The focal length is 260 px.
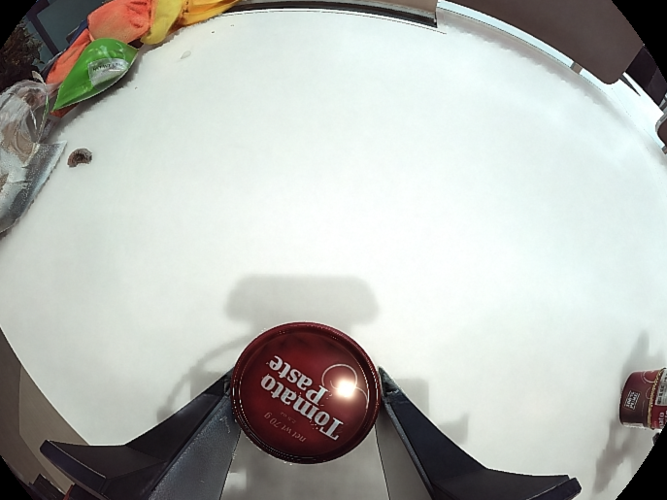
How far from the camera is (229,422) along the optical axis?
7.3 centimetres

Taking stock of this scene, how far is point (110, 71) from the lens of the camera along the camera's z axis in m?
0.196

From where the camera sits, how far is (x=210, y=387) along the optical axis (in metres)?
0.077

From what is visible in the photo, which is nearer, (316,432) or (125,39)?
(316,432)

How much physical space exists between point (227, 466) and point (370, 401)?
0.059 metres

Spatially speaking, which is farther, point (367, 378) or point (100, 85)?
point (100, 85)

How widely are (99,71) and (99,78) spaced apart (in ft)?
0.033

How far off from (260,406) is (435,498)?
0.062 metres

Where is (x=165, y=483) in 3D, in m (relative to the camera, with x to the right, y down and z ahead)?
(-0.041, 0.058, 0.037)

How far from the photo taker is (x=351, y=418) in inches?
2.94

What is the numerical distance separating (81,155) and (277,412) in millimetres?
310

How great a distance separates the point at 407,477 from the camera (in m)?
0.052

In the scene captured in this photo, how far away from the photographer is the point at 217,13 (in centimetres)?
28.5

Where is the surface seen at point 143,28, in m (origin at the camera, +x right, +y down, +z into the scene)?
(-0.287, -0.342, 0.223)

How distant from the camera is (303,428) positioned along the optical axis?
0.073 meters

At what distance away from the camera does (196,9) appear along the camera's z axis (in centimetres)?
27.4

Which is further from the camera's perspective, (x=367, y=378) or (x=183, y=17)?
(x=183, y=17)
